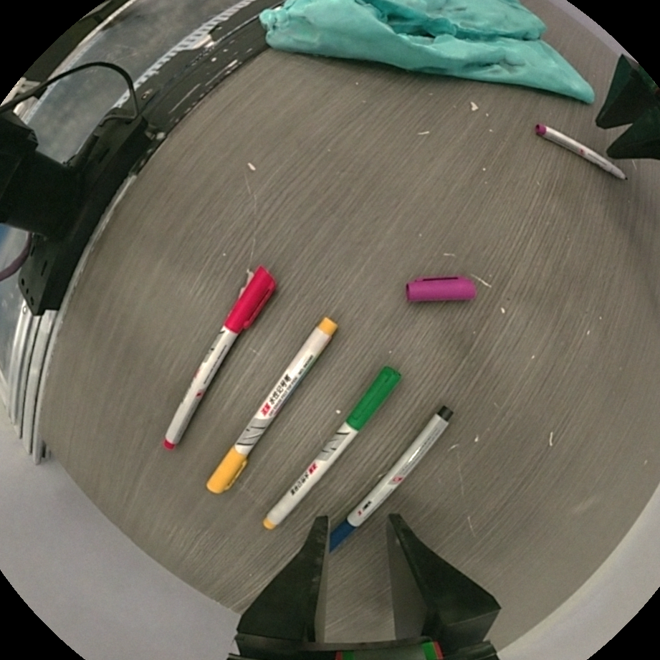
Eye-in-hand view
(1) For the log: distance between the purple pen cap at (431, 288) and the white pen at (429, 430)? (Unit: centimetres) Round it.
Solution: ~8 cm
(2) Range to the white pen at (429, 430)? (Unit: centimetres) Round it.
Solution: ~15 cm
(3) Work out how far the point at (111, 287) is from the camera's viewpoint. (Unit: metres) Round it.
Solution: ~0.17 m
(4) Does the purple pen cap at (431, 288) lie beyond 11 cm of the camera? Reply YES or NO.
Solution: YES
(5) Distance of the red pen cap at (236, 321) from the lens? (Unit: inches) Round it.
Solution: ~6 in
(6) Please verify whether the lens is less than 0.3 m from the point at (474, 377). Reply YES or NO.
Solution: YES
